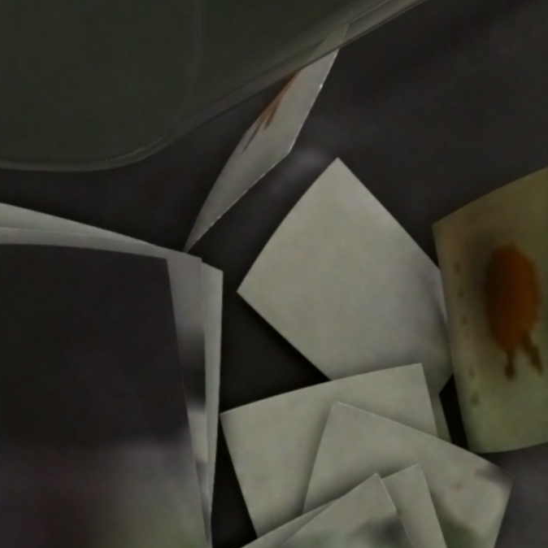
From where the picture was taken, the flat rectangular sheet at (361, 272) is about 20.6 cm away.
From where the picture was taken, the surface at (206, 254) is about 18.9 cm away.
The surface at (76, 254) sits 14.9 cm from the camera.
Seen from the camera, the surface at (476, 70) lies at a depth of 25.2 cm.
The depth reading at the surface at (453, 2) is 25.3 cm.
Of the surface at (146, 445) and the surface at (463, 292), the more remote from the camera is the surface at (463, 292).
